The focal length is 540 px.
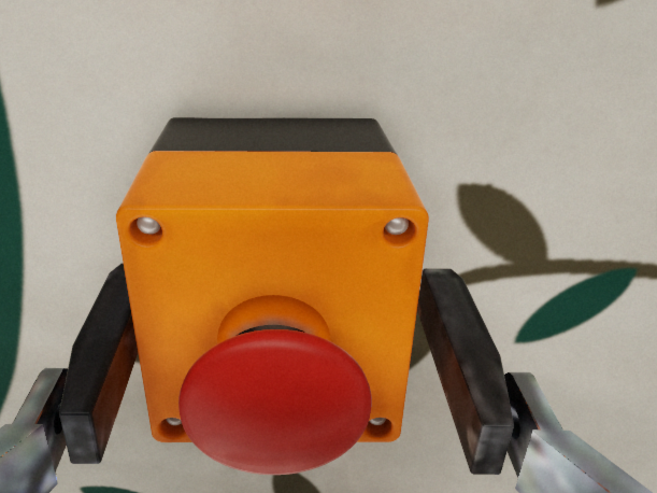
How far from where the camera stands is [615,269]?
0.218 metres

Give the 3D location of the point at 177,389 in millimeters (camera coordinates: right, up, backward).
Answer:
(-41, -38, -150)

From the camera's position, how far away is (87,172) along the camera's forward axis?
0.585ft

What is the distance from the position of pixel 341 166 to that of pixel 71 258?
4.59 inches

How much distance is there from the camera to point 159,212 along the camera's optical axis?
0.393 ft

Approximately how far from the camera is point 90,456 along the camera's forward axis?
0.392ft

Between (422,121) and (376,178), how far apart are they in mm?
52

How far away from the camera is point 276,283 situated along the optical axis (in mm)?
133

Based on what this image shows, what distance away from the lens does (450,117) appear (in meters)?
0.180

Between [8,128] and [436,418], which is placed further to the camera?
[436,418]

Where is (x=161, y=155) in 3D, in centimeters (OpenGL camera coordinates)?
(-4.5, 2.5, -14.3)

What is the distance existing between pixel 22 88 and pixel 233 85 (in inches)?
2.66

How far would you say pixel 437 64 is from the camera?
0.170 meters

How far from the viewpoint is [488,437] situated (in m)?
0.123

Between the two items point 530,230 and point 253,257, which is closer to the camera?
point 253,257

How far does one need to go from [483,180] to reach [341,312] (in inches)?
3.27

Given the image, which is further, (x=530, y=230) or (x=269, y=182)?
(x=530, y=230)
